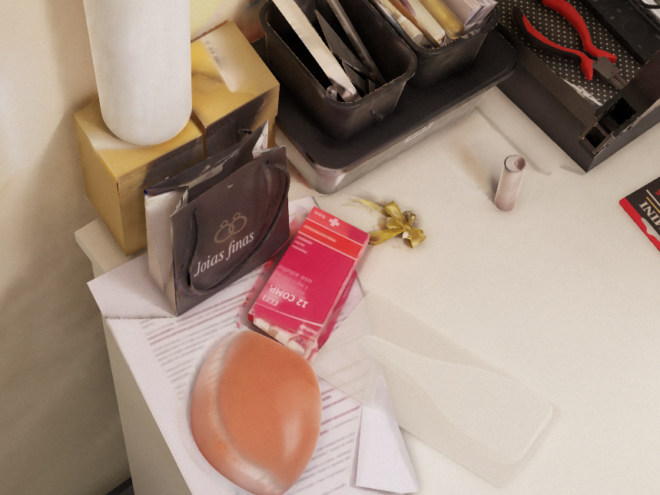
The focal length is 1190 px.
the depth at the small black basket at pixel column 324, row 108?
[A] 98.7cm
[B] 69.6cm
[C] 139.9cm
A
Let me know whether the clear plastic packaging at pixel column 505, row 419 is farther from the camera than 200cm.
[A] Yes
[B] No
B
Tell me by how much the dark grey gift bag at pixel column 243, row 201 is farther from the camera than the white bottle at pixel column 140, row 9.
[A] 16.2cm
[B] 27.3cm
A
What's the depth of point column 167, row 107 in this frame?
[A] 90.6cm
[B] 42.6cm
A
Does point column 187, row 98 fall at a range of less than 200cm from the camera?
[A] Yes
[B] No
A
